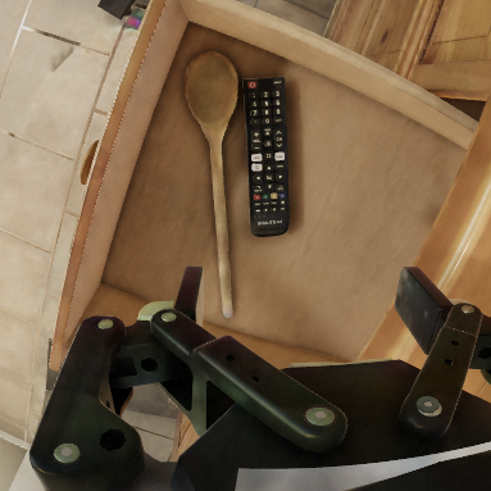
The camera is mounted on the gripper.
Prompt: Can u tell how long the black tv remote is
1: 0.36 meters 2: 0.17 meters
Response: 2

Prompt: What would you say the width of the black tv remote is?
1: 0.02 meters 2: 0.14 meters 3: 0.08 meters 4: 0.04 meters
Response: 4

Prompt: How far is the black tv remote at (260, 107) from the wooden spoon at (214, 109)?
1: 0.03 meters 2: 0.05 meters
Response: 2

